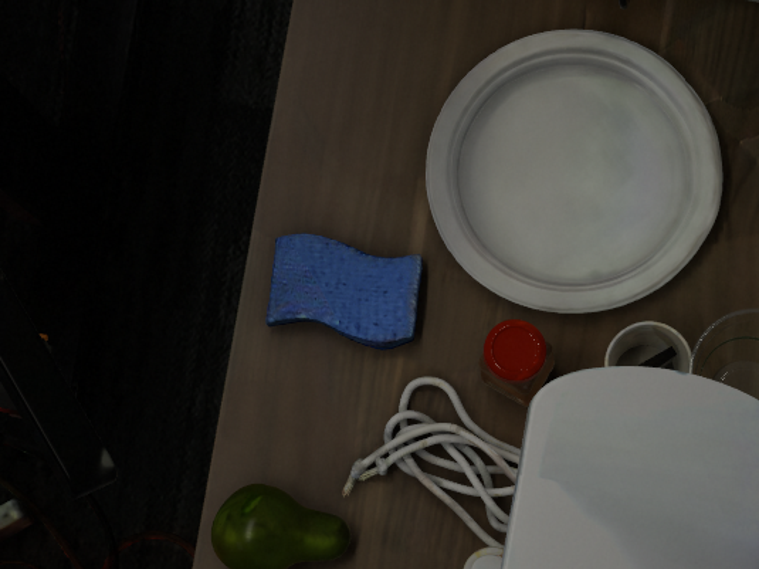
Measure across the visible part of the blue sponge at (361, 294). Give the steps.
Physical size ≈ 11.0 cm
Opposite edges: (271, 277), (417, 305)
Size in the image = sqrt((417 - 271)^2 + (305 - 277)^2) = 149 px
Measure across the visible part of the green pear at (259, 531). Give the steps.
Physical size ≈ 8.4 cm
Opposite edges: (218, 512), (322, 560)
Size in the image = sqrt((322 - 218)^2 + (560 - 512)^2) = 115 px
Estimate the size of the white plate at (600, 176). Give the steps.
Physical size ≈ 22.0 cm
Opposite edges: (425, 171), (722, 171)
Size in the image = 722 - 425 = 297 px
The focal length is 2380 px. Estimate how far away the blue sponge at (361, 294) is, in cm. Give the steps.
Distance from the camera = focal length * physical size / size in the image = 2380 * 11.0 / 149 = 175.7 cm
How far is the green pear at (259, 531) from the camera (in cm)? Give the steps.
Distance from the camera = focal length * physical size / size in the image = 2380 * 8.4 / 115 = 173.8 cm
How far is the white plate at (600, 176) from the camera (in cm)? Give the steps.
Distance from the camera = focal length * physical size / size in the image = 2380 * 22.0 / 297 = 176.3 cm
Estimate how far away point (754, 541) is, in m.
1.434
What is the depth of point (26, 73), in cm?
292.6
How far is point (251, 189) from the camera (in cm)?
289.0
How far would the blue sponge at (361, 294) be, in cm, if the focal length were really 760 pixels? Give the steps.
Distance from the camera = focal length * physical size / size in the image = 760 * 11.0 / 149 = 56.1 cm
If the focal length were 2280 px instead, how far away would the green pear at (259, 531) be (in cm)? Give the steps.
Distance from the camera = focal length * physical size / size in the image = 2280 * 8.4 / 115 = 166.5 cm
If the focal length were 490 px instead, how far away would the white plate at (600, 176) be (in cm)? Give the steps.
Distance from the camera = focal length * physical size / size in the image = 490 * 22.0 / 297 = 36.3 cm
